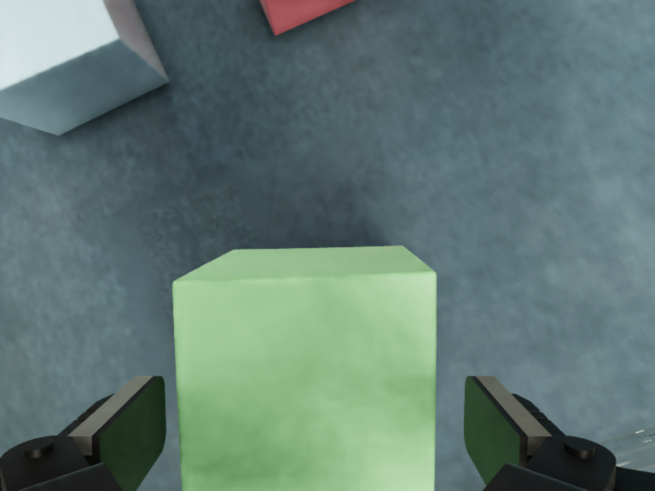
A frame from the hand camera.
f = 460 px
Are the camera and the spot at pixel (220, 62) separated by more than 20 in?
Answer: No
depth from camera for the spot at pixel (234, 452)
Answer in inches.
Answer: Roughly 4.9 in
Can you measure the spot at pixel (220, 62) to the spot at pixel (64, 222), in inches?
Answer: Roughly 4.9 in
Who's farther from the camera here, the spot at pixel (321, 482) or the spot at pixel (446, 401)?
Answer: The spot at pixel (446, 401)
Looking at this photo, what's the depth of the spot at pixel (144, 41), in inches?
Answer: Roughly 9.1 in
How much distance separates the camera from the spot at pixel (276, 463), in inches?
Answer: Roughly 4.9 in
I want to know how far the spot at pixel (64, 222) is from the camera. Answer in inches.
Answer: Roughly 10.2 in
